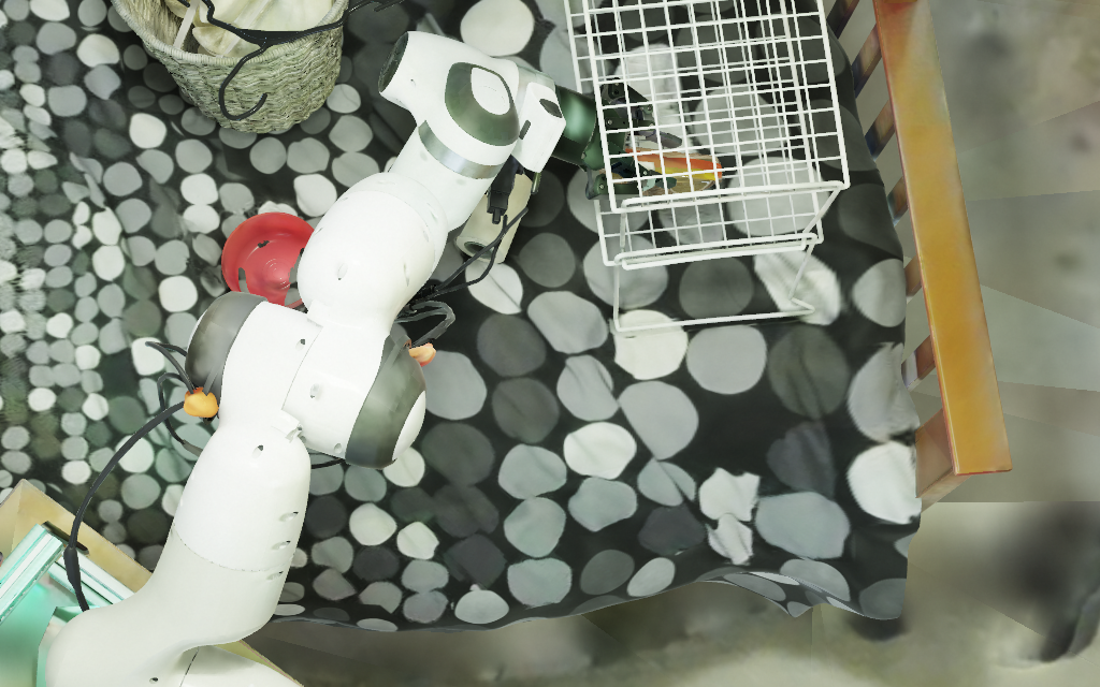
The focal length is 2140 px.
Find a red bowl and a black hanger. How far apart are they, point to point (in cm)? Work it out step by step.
Red bowl: pixel (270, 227), depth ~ 251.2 cm
Black hanger: pixel (279, 39), depth ~ 228.9 cm
Difference across the image ~ 19.3 cm
Depth difference = 251.2 - 228.9 = 22.3 cm
Total distance = sqrt(difference across the image**2 + depth difference**2) = sqrt(19.3**2 + 22.3**2) = 29.5 cm
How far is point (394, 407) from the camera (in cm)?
185.1
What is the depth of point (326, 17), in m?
2.313
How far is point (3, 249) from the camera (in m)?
2.486
